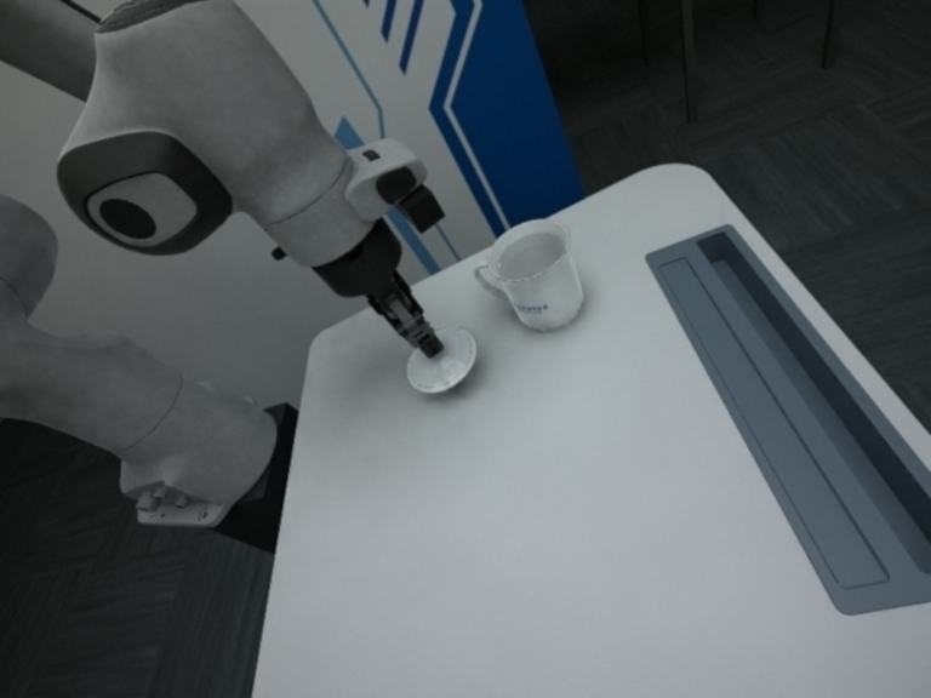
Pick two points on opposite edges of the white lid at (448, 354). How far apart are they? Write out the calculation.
True size ≈ 9.0 cm
Edge pixels: (412, 387), (472, 334)
Size in the image = √((472 − 412)² + (387 − 334)²) = 80 px
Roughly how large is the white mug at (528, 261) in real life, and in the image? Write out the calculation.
True size ≈ 12.0 cm
Edge pixels: (499, 236), (580, 306)
Size in the image = √((580 − 499)² + (306 − 236)²) = 107 px
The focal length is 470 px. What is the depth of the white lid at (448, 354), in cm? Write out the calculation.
Distance from the camera = focal length × true size ÷ size in the image = 470 × 9.0 ÷ 80 = 52.9 cm
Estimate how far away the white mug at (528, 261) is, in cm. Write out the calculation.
Distance from the camera = focal length × true size ÷ size in the image = 470 × 12.0 ÷ 107 = 52.7 cm
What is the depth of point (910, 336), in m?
1.086
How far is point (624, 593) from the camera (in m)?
0.365
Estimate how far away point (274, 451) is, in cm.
62.2
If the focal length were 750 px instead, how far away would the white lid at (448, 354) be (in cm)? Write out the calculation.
Distance from the camera = focal length × true size ÷ size in the image = 750 × 9.0 ÷ 80 = 84.4 cm
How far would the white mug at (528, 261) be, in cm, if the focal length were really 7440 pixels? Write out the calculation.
Distance from the camera = focal length × true size ÷ size in the image = 7440 × 12.0 ÷ 107 = 834.4 cm
